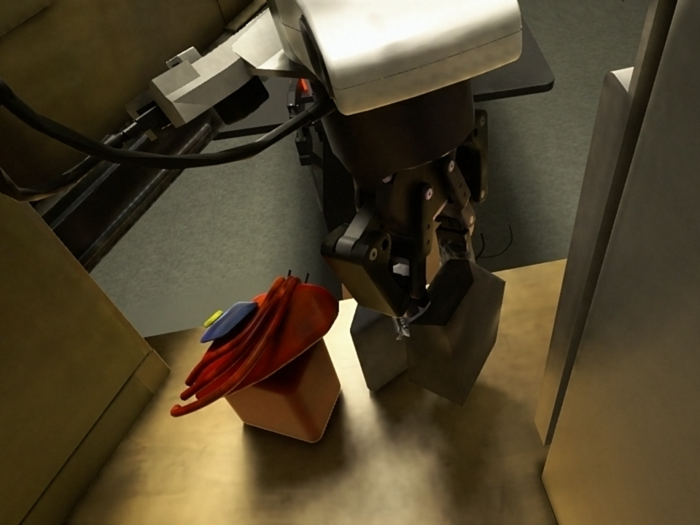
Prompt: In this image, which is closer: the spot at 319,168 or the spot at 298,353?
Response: the spot at 298,353

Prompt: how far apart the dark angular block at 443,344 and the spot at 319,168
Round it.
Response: 81 cm

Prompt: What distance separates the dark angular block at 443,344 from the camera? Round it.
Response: 29 cm

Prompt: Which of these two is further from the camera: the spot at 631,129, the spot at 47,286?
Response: the spot at 47,286

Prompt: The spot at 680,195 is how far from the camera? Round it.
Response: 14 cm

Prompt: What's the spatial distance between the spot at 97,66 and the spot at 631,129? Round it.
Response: 37 cm

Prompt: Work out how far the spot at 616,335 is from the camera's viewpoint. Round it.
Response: 20 cm

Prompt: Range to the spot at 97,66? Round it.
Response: 40 cm

